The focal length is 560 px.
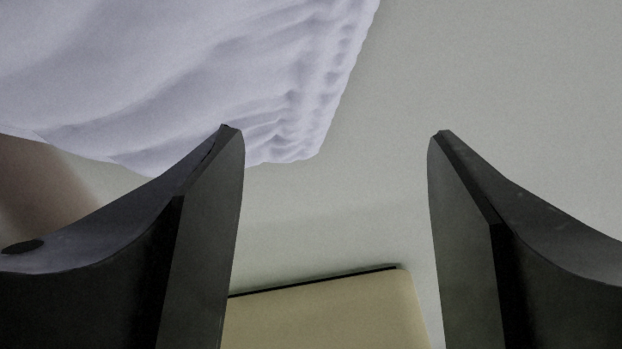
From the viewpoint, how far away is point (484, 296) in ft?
0.305

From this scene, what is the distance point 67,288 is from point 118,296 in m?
0.015

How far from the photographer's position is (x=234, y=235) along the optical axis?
0.460 feet

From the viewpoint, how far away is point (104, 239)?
8.1cm

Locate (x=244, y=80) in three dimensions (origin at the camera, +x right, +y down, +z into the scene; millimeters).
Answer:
(-28, -39, 233)

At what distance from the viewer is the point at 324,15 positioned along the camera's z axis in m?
0.212

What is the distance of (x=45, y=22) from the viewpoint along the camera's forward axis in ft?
0.641

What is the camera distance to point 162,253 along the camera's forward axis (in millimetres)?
93

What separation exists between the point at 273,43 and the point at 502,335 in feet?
0.532

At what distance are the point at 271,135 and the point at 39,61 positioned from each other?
0.332ft

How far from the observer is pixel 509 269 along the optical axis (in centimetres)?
8.6

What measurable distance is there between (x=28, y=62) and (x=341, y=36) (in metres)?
0.119

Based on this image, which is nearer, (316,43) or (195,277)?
(195,277)

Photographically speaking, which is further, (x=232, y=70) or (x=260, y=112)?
(x=260, y=112)

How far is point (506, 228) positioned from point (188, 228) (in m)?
0.053

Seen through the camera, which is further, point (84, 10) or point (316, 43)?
point (316, 43)

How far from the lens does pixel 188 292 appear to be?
0.101 meters

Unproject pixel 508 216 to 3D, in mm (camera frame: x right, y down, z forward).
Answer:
(32, 7, 90)

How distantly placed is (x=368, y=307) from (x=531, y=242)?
36.4 centimetres

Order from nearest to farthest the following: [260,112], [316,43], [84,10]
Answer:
[84,10] < [316,43] < [260,112]

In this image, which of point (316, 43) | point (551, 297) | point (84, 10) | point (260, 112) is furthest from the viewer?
point (260, 112)

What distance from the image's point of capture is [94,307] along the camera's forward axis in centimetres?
6.9

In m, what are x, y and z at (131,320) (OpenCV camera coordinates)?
(-0.026, 0.021, 0.081)
